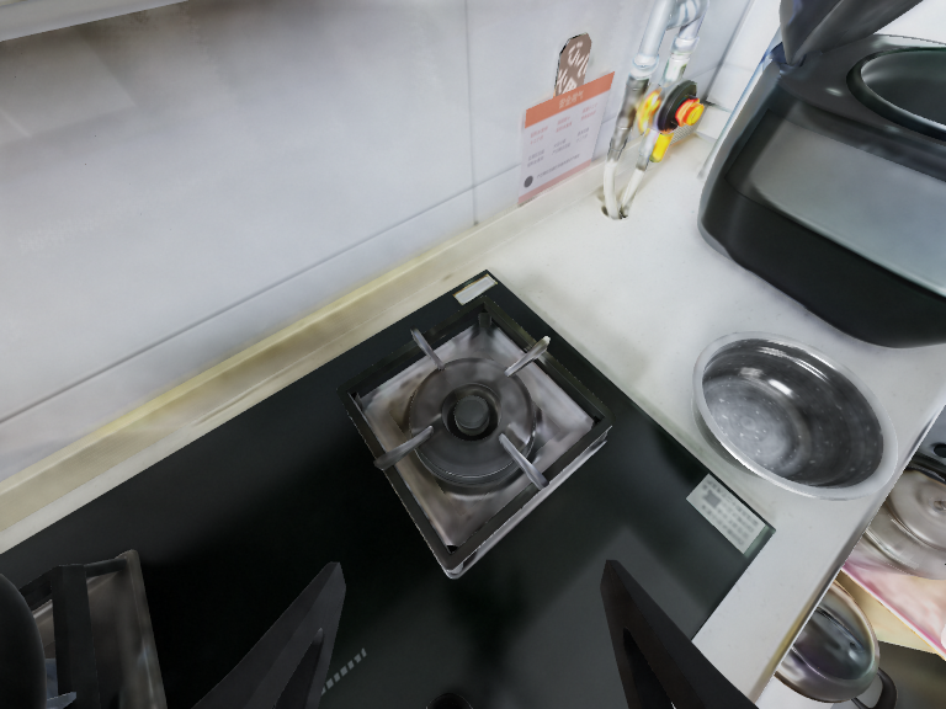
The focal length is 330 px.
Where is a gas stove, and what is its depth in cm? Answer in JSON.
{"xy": [350, 396], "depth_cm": 33.9}
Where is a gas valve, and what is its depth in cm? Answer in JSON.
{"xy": [681, 97], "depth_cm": 43.5}
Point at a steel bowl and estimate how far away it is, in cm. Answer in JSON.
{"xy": [771, 414], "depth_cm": 37.9}
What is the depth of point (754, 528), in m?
0.315
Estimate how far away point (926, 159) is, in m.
0.291
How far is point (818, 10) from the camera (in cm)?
31.2
